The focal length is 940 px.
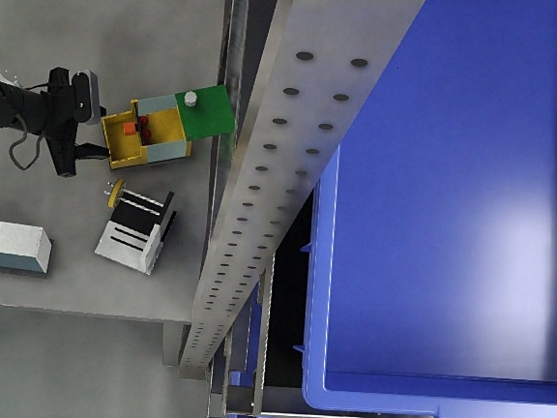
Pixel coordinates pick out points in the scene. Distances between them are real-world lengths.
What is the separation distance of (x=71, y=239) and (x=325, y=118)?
3.279ft

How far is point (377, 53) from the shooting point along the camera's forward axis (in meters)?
0.49

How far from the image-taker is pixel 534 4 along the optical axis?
3.437 feet

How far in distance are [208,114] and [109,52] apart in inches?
9.40

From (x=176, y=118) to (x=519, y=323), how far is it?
736mm

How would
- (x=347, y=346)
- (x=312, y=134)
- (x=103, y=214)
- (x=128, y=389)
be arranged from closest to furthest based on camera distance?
(x=312, y=134), (x=347, y=346), (x=103, y=214), (x=128, y=389)

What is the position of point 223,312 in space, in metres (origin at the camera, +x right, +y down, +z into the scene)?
(-0.078, 0.146, 1.332)

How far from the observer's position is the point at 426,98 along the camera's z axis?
1.02 meters

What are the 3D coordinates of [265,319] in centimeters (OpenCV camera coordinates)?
(-1.4, 11.6, 98.0)

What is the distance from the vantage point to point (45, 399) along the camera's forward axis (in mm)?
2212

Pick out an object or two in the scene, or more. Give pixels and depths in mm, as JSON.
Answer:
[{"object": "yellow ring", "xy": [114, 202], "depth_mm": 1448}, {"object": "yellow box", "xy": [176, 110], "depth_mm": 1544}, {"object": "holder", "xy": [25, 247], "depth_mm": 1373}, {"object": "white black rack", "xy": [146, 219], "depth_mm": 1524}]

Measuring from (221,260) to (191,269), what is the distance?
20.60 inches

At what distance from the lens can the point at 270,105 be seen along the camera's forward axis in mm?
572

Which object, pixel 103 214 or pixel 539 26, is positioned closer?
pixel 539 26

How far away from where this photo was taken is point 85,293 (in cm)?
149.1

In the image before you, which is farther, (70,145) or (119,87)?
(119,87)

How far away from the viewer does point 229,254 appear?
975 mm

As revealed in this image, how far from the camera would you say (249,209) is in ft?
2.63
